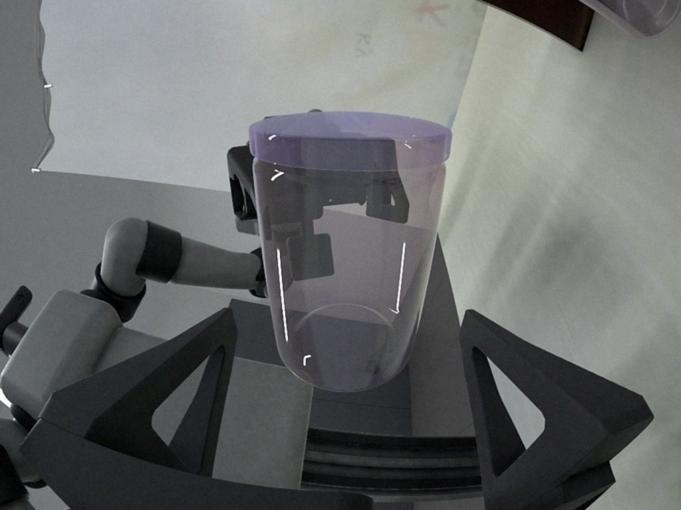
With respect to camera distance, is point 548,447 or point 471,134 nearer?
point 548,447

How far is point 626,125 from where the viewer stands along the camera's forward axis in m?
0.153

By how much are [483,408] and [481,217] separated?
0.353 meters

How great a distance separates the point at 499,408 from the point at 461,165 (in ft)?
1.555

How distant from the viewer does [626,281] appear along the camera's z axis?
0.497ft

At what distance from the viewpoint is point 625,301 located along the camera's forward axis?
0.490 ft

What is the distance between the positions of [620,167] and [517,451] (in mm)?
211

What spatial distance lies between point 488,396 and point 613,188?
0.637ft

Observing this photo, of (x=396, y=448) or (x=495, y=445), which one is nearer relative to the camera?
(x=495, y=445)

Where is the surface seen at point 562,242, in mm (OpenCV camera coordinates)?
(192, -11, 228)

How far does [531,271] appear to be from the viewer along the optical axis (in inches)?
10.66

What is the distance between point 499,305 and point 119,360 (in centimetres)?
45.9

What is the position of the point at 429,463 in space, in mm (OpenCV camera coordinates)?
(132, 310, 390)

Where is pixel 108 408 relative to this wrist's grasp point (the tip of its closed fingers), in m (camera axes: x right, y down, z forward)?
(-0.049, 0.005, -0.072)

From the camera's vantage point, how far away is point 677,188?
0.111 metres

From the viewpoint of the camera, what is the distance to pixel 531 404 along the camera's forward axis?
0.223 m

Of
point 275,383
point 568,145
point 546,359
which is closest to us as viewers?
point 546,359

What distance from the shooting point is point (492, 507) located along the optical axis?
0.072 m

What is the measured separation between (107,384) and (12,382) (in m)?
0.401

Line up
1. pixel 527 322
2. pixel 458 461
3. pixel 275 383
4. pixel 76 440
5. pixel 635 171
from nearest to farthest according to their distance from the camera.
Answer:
pixel 76 440
pixel 635 171
pixel 527 322
pixel 275 383
pixel 458 461

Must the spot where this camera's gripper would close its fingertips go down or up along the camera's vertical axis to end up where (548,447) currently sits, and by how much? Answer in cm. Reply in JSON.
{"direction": "down", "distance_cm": 2.0}

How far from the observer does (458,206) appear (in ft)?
1.593

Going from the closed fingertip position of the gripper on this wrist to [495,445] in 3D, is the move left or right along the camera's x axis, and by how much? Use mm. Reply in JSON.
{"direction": "right", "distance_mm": 48}

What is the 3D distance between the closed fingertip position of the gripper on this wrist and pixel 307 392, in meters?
0.273

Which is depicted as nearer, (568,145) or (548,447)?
(548,447)

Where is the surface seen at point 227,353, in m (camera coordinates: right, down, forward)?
(-0.042, 0.037, 0.109)

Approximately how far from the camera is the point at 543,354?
71 mm
